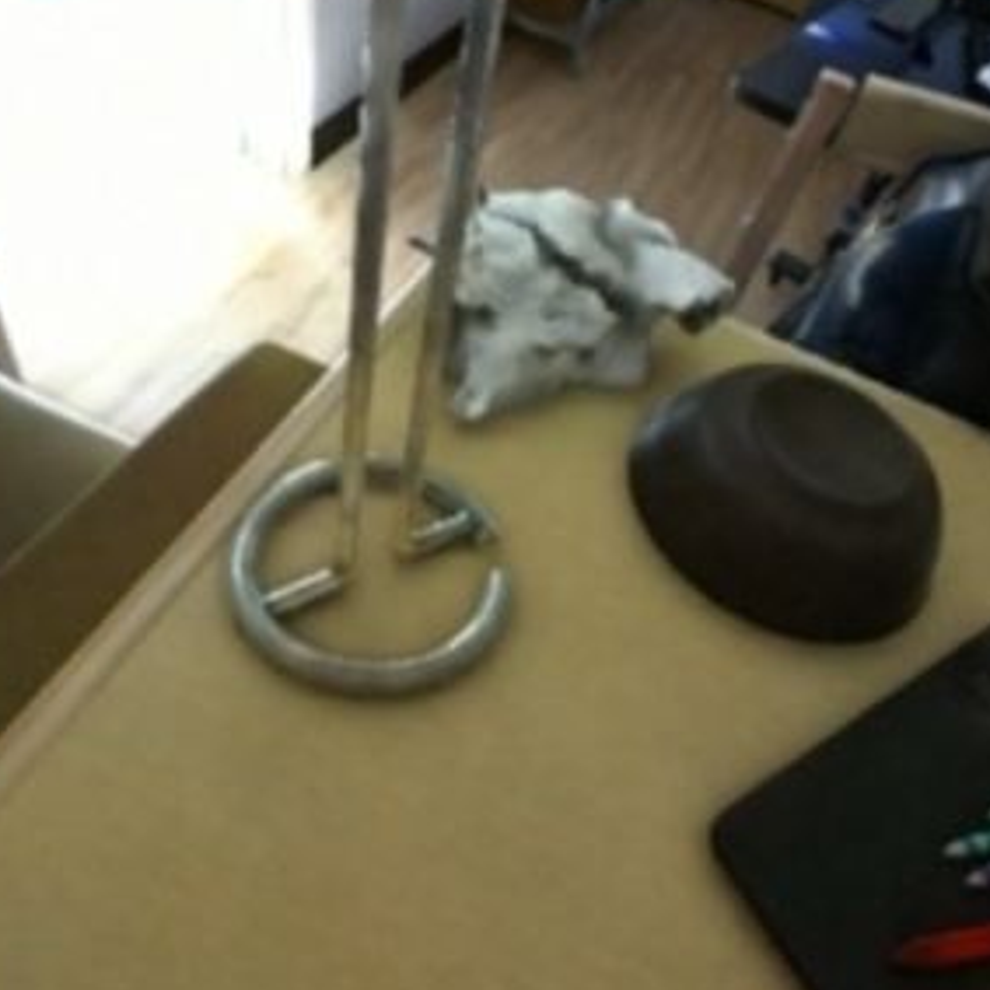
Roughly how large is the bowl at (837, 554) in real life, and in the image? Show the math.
True span ≈ 18.3 cm
Opposite edges: (639, 423), (934, 571)
Apparent span = √((934 − 639)² + (571 − 423)²) = 330 px
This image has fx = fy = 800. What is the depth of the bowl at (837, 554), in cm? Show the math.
Distance from the camera = focal length × true span ÷ apparent span = 800 × 18.3 ÷ 330 = 44.4 cm
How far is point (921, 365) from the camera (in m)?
0.62
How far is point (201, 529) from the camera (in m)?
0.40
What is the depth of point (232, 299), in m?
1.62
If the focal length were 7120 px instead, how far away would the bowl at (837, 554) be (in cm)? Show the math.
Distance from the camera = focal length × true span ÷ apparent span = 7120 × 18.3 ÷ 330 = 394.8 cm
